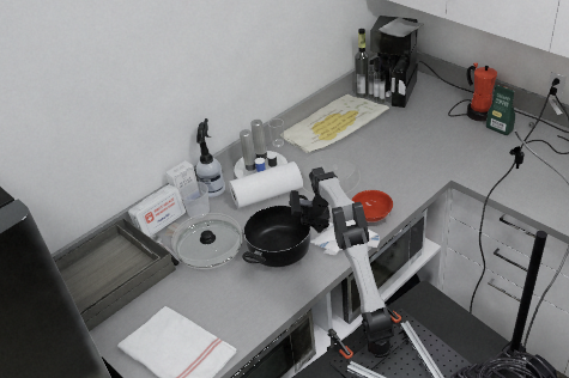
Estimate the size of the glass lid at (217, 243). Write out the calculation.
Real size ≈ 24.7 cm
Endpoints: (175, 243), (241, 243)
Size in the image = 241 - 175 = 66 px
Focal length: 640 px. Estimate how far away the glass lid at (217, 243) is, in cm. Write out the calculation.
Depth = focal length × real size / size in the image = 640 × 24.7 / 66 = 239.5 cm
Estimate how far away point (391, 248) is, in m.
2.610
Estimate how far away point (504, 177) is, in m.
2.644
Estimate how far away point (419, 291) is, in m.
2.129
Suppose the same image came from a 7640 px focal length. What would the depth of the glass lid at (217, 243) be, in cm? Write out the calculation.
Depth = focal length × real size / size in the image = 7640 × 24.7 / 66 = 2859.2 cm
